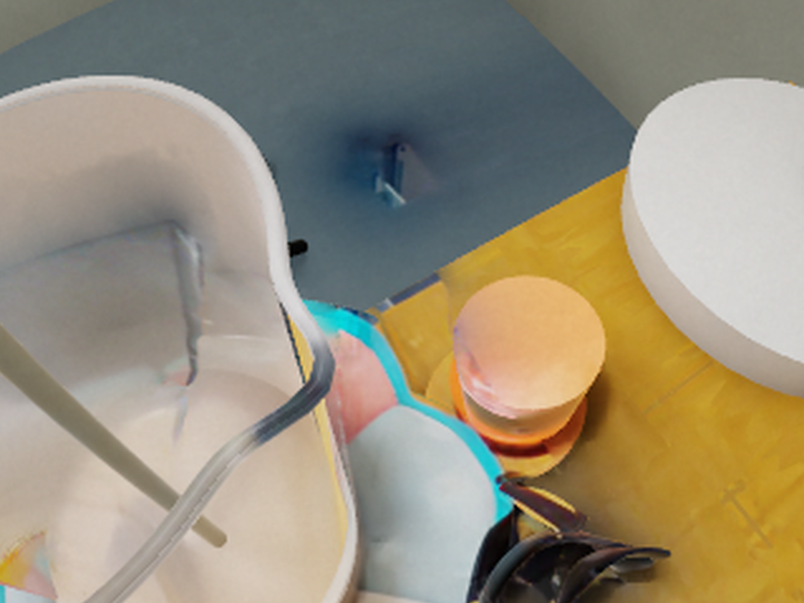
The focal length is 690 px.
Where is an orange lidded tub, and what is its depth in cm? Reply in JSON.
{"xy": [522, 334], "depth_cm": 21.2}
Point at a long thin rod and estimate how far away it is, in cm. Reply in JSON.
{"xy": [13, 362], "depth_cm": 8.8}
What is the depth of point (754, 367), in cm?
24.2
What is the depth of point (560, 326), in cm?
21.3
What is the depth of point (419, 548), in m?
0.217
